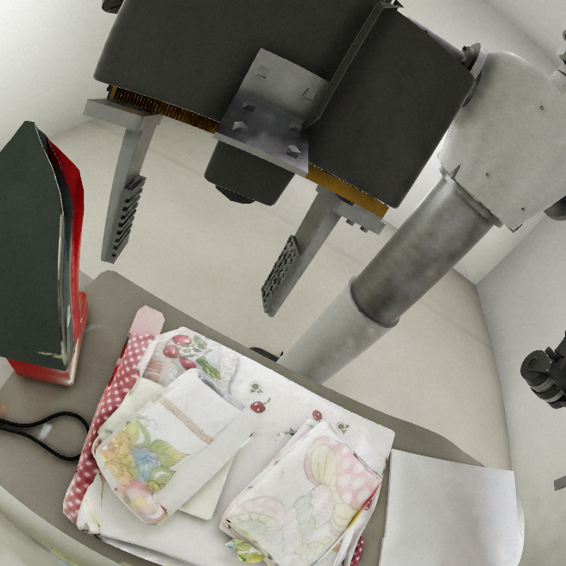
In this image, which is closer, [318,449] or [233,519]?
[233,519]

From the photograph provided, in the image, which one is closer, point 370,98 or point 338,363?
point 370,98

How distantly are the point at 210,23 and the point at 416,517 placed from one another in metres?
0.668

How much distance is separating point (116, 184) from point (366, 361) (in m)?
1.870

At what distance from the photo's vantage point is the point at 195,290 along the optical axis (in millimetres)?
1622

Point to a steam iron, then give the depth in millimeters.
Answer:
(43,324), 258 millimeters

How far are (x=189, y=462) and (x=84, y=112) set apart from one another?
1.073 ft

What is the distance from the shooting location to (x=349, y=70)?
0.093m

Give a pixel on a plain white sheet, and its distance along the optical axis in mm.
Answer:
(462,528), 420 mm

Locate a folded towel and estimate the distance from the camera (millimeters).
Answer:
(163,430), 300 millimeters

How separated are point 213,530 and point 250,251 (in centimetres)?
180.5

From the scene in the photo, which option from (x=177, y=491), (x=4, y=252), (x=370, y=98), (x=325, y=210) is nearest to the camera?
(x=370, y=98)

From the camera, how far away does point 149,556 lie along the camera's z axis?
23.7cm

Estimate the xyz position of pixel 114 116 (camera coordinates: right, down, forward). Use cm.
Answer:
(-6.3, -6.2, 9.3)

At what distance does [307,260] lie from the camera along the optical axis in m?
0.147

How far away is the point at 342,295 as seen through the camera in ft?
2.669

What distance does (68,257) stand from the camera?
261mm

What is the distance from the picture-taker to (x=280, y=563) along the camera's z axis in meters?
0.248

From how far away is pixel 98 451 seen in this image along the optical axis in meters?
0.253

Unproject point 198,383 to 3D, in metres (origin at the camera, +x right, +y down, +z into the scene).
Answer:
(-0.103, 0.122, 0.355)
